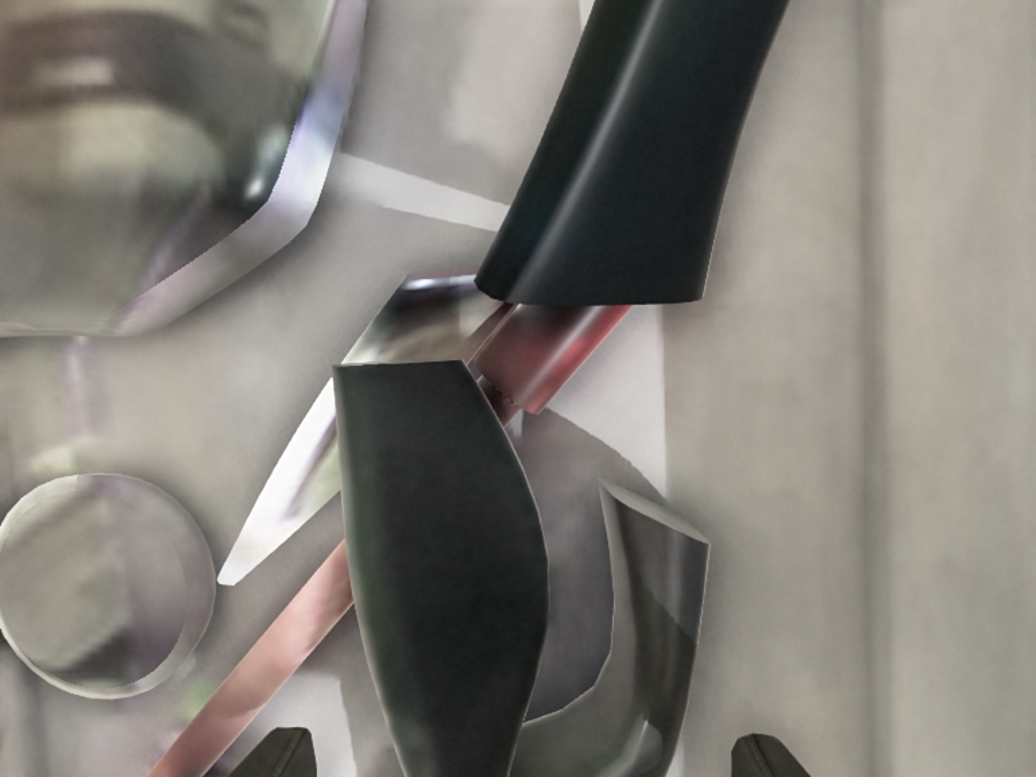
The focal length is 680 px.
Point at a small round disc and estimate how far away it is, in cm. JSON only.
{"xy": [88, 617], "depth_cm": 11.6}
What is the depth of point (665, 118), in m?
0.073
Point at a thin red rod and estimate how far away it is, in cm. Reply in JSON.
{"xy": [308, 625], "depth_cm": 10.9}
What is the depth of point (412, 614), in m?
0.080
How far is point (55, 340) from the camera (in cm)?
11.8
